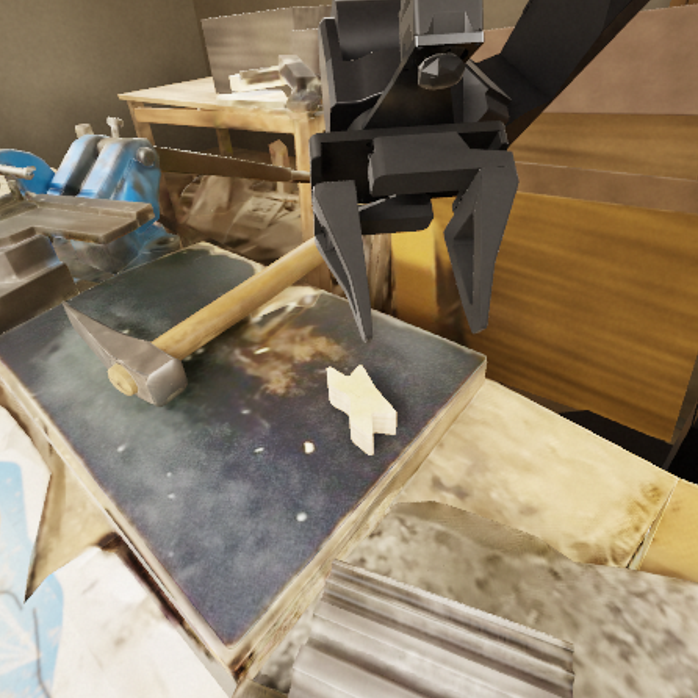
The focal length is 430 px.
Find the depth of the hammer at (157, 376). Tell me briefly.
The camera sees the hammer at (157, 376) at a depth of 26.2 centimeters.
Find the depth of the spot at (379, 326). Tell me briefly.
The camera sees the spot at (379, 326) at a depth of 33.7 centimeters.
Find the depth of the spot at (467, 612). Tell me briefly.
The camera sees the spot at (467, 612) at a depth of 12.0 centimeters.
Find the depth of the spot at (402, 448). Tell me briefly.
The camera sees the spot at (402, 448) at a depth of 24.6 centimeters.
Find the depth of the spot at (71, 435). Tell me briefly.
The camera sees the spot at (71, 435) at a depth of 26.2 centimeters.
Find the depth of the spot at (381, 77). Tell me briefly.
The camera sees the spot at (381, 77) at a depth of 21.4 centimeters.
